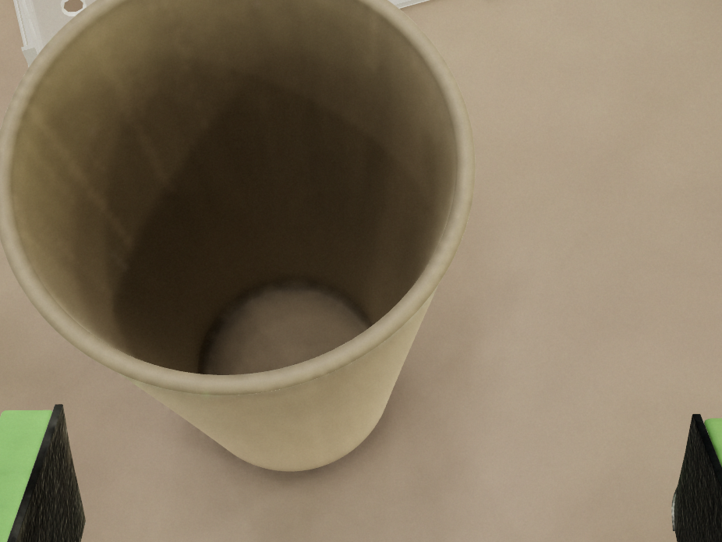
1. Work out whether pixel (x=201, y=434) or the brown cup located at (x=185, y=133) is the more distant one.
pixel (x=201, y=434)
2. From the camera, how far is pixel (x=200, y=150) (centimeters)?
25.2 cm
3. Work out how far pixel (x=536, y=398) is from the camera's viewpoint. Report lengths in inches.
13.0 in
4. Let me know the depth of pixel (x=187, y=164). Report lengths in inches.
10.0 in
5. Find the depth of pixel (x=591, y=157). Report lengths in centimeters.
35.9 cm
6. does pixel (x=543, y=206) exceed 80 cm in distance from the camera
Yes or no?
no
